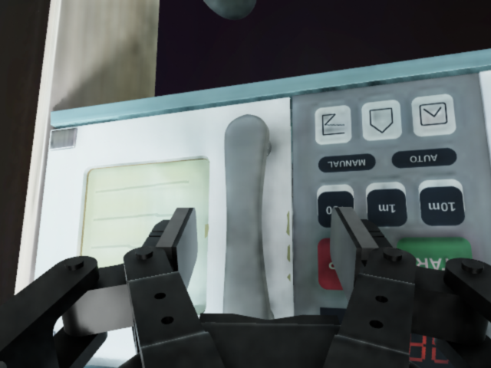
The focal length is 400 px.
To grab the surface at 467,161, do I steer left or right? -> right
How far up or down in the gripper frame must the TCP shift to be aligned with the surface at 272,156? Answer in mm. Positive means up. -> 20
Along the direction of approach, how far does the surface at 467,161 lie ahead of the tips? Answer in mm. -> 22
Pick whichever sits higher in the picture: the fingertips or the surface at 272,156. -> the surface at 272,156
